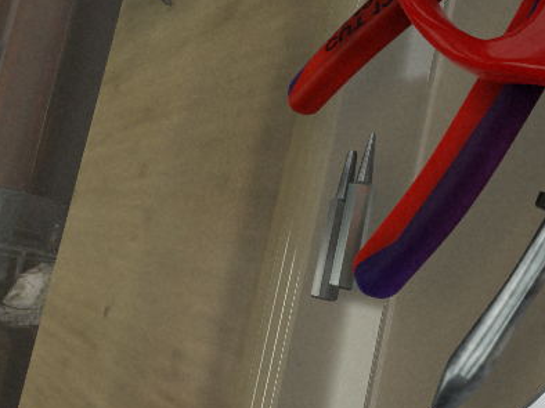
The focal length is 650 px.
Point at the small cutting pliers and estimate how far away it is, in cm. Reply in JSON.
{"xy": [459, 145], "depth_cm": 13.0}
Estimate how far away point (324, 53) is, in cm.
18.2
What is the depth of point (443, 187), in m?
0.131
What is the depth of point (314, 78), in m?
0.183
